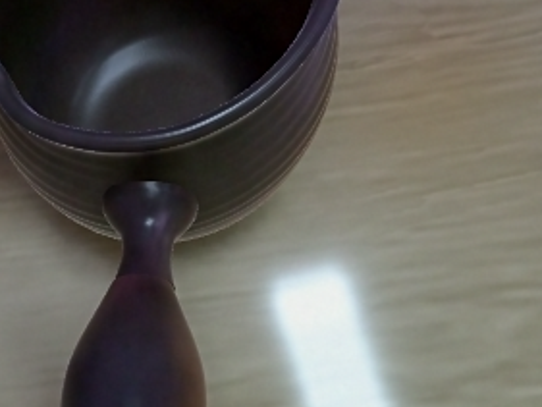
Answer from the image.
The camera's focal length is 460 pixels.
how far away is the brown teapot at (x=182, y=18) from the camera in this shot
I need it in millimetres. 197 mm.
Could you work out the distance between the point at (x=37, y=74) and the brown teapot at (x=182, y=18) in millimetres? 61 mm.
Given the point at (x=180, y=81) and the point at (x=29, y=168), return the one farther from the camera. The point at (x=180, y=81).
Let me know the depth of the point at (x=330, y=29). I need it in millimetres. 136 mm.
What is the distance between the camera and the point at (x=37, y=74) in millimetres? 168 mm.
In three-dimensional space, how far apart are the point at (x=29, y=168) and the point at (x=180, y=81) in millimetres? 87 mm.
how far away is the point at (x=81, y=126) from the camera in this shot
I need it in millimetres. 183 mm.
